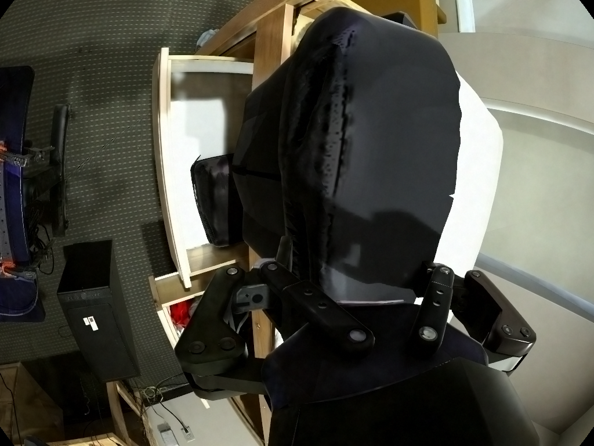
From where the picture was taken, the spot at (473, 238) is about eighty-nine centimetres away.
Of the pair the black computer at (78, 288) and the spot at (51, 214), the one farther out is the spot at (51, 214).
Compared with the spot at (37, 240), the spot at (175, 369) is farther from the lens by one hundred seven centimetres.
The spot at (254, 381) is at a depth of seven centimetres.
